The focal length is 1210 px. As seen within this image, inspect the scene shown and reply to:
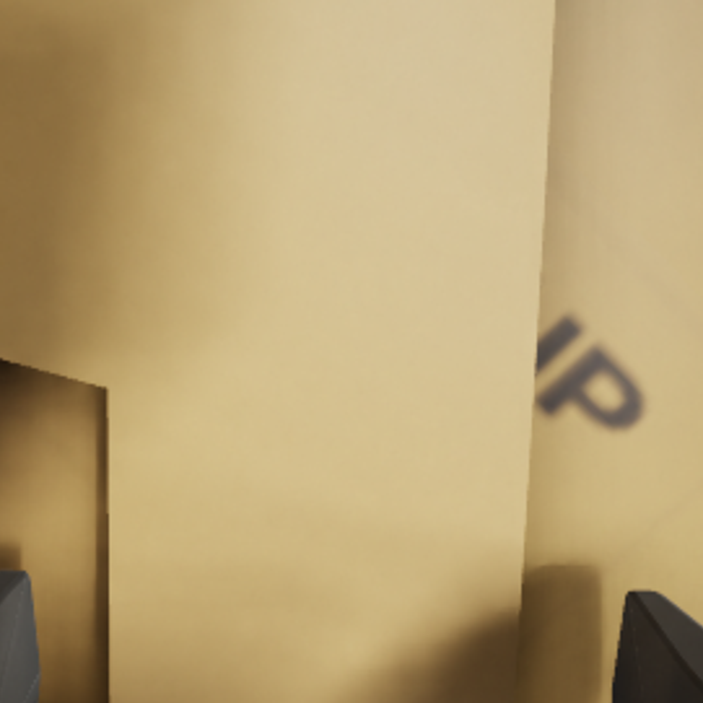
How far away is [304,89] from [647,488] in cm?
5.2

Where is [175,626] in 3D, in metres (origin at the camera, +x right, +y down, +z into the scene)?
(-0.017, 0.026, 0.116)

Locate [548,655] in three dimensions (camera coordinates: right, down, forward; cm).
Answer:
(2.0, 3.1, 12.6)

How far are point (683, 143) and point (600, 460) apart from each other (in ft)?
0.104

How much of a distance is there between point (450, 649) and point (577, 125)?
0.166 ft

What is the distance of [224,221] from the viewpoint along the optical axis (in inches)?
4.17

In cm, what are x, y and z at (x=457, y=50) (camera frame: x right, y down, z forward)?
(0.9, -2.6, 10.3)

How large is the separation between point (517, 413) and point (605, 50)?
0.113ft

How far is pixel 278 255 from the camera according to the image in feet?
0.351

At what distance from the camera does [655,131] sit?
11.3cm

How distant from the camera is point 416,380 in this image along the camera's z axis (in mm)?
111

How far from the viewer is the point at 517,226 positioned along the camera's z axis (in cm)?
10.8

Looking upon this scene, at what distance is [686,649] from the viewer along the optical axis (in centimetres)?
9.6

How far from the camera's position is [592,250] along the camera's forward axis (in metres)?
0.116

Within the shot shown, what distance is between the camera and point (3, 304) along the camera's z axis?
0.353ft

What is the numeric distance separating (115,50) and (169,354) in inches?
1.07

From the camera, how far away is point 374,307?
0.109 metres

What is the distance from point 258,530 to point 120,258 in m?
0.028
